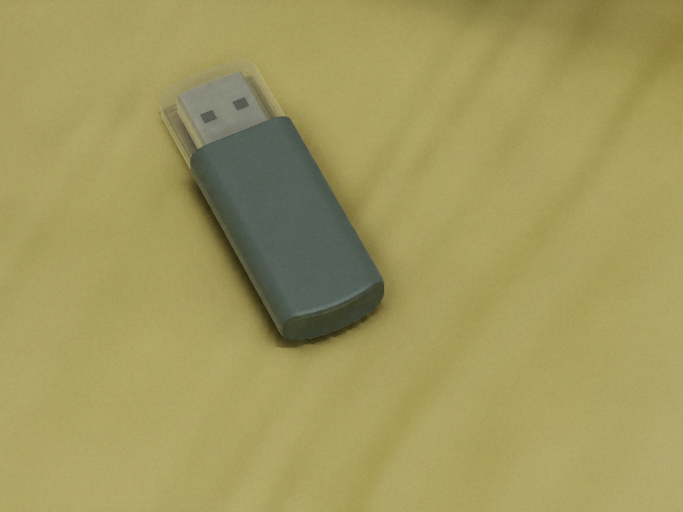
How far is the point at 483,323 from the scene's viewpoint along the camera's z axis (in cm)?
50.7

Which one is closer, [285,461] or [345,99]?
[285,461]

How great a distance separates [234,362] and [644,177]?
7.7 centimetres

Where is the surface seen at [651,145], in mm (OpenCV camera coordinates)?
(53, -19, 526)

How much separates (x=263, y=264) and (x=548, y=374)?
5.0cm

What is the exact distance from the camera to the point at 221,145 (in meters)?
0.515

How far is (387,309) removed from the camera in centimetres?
50.8

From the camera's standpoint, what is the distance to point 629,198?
52.0cm

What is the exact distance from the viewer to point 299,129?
52.8 cm

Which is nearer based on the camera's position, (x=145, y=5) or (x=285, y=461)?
(x=285, y=461)

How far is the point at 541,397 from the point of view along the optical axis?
49.9cm

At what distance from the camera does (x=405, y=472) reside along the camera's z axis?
492 millimetres

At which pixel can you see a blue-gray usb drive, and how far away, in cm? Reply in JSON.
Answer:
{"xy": [315, 274], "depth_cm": 50.1}

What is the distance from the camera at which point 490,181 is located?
52.2 centimetres

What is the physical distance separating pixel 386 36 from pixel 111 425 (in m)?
0.090

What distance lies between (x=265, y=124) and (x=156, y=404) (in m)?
0.052

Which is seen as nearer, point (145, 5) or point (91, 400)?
point (91, 400)

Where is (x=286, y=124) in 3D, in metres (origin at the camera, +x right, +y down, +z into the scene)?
(-0.009, -0.022, 0.517)
